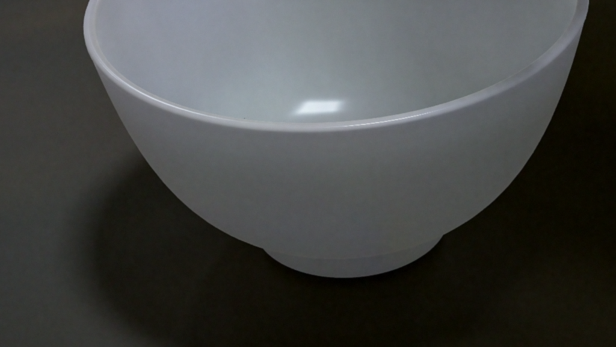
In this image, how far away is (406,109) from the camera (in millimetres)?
443

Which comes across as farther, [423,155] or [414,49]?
[414,49]

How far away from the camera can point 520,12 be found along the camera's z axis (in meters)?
0.423

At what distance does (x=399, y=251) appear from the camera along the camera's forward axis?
1.338 ft

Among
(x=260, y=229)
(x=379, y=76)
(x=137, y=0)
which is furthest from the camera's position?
(x=379, y=76)

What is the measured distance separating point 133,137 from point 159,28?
1.96 inches

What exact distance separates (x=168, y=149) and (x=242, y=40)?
81 millimetres

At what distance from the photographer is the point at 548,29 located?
410 mm

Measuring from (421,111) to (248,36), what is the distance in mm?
106

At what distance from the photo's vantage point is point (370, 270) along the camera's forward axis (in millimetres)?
408

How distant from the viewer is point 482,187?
376 mm

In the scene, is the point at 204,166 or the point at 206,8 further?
the point at 206,8

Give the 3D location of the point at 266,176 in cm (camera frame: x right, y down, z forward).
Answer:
(-0.9, 0.1, 36.0)

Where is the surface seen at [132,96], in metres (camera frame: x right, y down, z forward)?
(-0.037, -0.016, 0.366)

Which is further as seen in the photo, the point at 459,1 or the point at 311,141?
the point at 459,1

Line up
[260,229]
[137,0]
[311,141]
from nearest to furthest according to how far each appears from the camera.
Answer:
[311,141] < [260,229] < [137,0]

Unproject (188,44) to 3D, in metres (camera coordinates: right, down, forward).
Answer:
(-0.030, -0.032, 0.435)

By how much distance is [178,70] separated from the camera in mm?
432

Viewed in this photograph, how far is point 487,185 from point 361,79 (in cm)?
8.1

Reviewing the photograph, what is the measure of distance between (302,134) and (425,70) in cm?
10.3

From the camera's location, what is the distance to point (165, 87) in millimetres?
426

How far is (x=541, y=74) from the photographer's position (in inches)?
14.29
